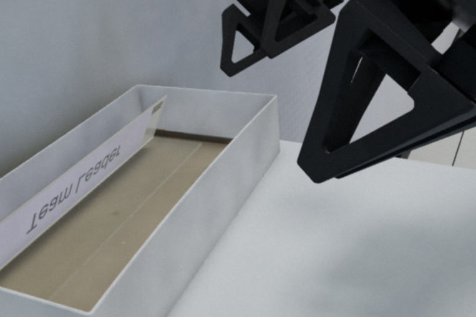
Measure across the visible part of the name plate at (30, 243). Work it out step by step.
Actual span ≈ 5.7 cm
Opposite edges: (56, 178), (105, 242)
Span in the image = √((105 - 56)² + (242 - 178)²) = 81 px
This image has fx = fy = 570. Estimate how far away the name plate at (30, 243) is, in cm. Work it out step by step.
Distance from the camera = focal length · actual span / span in the image = 570 · 5.7 / 81 = 40.1 cm
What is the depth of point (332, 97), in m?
0.253
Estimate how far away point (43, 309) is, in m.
0.276
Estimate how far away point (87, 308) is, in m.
0.342
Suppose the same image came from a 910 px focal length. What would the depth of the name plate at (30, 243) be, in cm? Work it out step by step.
Distance from the camera = focal length · actual span / span in the image = 910 · 5.7 / 81 = 64.0 cm
